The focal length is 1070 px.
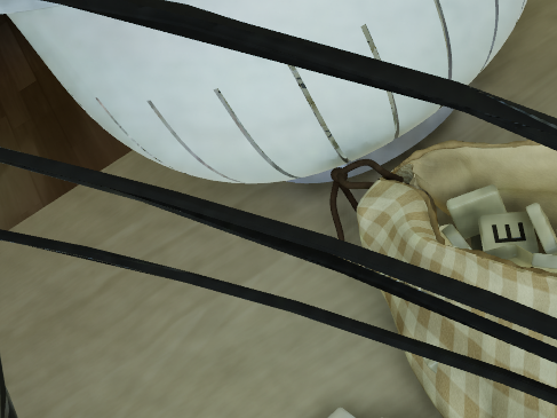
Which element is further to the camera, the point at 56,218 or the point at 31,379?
the point at 56,218

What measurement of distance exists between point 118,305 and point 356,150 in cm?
13.4

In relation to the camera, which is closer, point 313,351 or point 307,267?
point 313,351

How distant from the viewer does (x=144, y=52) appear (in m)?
0.371

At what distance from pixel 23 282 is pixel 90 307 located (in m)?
0.055

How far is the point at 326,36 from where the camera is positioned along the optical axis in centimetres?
36.5

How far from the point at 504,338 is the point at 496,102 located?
5.1 cm

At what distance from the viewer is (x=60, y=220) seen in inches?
21.56

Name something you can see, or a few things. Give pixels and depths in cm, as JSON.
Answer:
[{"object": "tile", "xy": [548, 241], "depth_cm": 36.4}]

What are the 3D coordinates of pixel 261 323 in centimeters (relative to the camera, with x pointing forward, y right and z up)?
(42.8, -0.7, -4.6)

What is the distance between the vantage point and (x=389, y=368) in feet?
1.254

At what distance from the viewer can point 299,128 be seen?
1.288 ft

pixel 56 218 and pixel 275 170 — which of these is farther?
pixel 56 218

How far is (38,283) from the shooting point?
51.5 cm

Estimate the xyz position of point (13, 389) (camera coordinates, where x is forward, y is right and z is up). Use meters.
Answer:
(0.465, -0.115, -0.079)

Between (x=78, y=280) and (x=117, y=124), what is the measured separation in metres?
0.111

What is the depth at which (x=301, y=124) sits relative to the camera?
391 mm

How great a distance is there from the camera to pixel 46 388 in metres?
0.456
